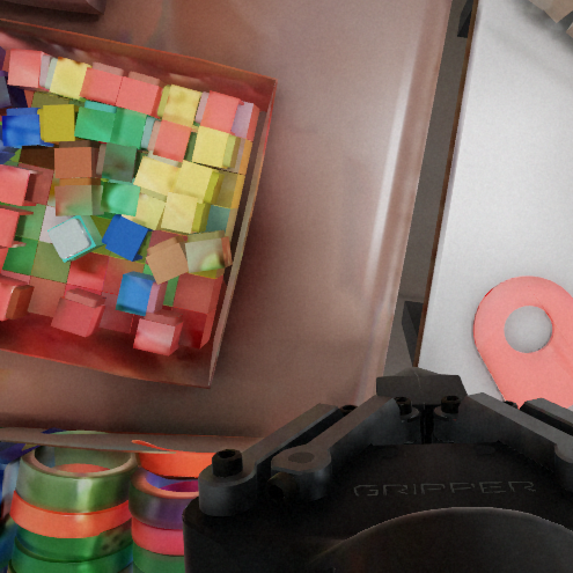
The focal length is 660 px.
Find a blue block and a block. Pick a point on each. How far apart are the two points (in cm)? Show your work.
Blue block: pixel (142, 296), depth ≈ 27.0 cm
Block: pixel (79, 230), depth ≈ 26.9 cm
Gap in the image plane ≈ 3.7 cm
Depth gap = 27.0 - 26.9 = 0.1 cm
Distance = √(gap in the image plane² + depth gap²) = √(3.7² + 0.1²) = 3.7 cm
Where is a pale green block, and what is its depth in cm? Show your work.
Position in the image: (211, 252)
Opposite edges: (186, 254), (230, 247)
Size in pixels = √((230 - 186)² + (254 - 247)²) = 45 px
Actual size ≈ 1.9 cm
Distance from the camera = focal length · actual size / size in pixels = 660 · 1.9 / 45 = 27.9 cm
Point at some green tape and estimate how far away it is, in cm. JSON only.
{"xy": [117, 536], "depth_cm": 26.4}
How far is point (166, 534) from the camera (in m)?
0.251
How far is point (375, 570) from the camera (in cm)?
8.1
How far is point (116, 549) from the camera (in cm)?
26.4
